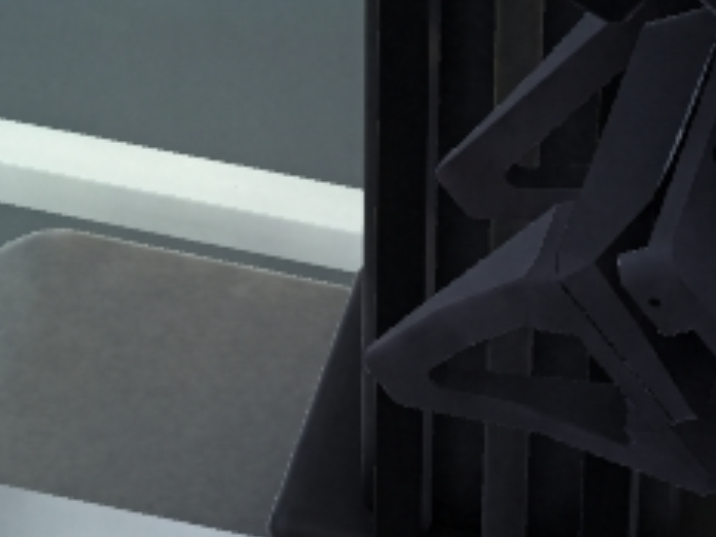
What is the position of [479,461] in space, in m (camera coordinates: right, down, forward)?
(0.039, 0.062, 2.291)

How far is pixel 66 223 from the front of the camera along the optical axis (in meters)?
2.78

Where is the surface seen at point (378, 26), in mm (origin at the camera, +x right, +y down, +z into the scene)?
(6, -72, 2127)

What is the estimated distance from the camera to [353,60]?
2.84 meters

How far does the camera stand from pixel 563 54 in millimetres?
1451

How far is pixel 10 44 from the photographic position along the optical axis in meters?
2.84

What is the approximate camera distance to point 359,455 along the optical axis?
2340mm

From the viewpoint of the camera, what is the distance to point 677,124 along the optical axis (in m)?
1.40

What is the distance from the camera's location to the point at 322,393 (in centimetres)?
236.1

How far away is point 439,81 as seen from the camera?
216.0 cm

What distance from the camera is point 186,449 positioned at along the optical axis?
245.2cm

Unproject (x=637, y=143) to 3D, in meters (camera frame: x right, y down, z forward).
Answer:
(0.055, -0.024, 1.398)
